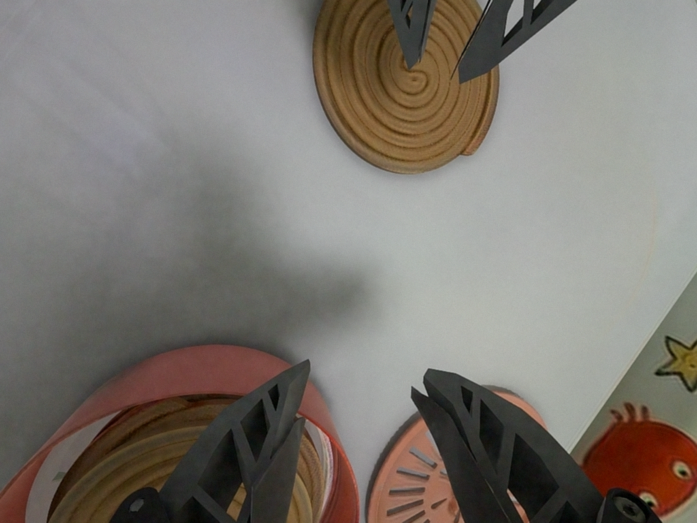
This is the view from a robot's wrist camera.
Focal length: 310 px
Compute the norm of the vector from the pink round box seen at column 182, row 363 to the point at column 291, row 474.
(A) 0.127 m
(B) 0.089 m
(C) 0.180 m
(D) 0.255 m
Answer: (B)
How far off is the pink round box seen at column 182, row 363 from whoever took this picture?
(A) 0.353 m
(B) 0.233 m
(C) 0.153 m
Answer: (C)
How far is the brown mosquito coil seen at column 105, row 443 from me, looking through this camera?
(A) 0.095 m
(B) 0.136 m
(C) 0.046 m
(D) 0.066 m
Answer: (B)
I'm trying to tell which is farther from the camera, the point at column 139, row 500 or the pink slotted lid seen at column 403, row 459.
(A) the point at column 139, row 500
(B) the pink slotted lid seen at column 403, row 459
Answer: (B)
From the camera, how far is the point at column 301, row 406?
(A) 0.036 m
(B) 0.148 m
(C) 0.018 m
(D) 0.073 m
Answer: (B)
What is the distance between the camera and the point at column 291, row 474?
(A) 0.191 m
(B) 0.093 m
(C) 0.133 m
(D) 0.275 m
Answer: (B)
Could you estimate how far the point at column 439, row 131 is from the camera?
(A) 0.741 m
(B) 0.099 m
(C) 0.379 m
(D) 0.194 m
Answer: (D)
